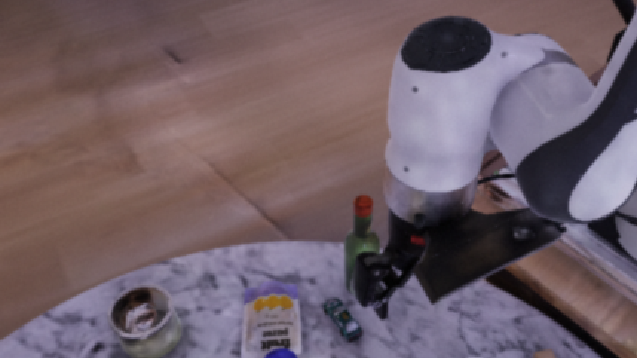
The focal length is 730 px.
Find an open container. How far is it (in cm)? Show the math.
Location: (150, 323)
Edge pixels: (131, 286), (156, 357)
Size in pixels = sqrt((156 - 131)^2 + (357 - 286)^2) = 75 px
True size ≈ 9.7 cm
Depth = focal length * true size / size in pixels = 730 * 9.7 / 75 = 94.4 cm
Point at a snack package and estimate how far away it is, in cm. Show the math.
Location: (263, 326)
Edge pixels: (243, 320), (299, 320)
Size in pixels = 299 - 243 = 56 px
True size ≈ 7.5 cm
Depth = focal length * true size / size in pixels = 730 * 7.5 / 56 = 97.8 cm
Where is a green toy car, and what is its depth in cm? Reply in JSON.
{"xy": [348, 321], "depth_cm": 96.5}
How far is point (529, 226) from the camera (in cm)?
67.2
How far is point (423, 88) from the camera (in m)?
0.560
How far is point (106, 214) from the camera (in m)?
2.063
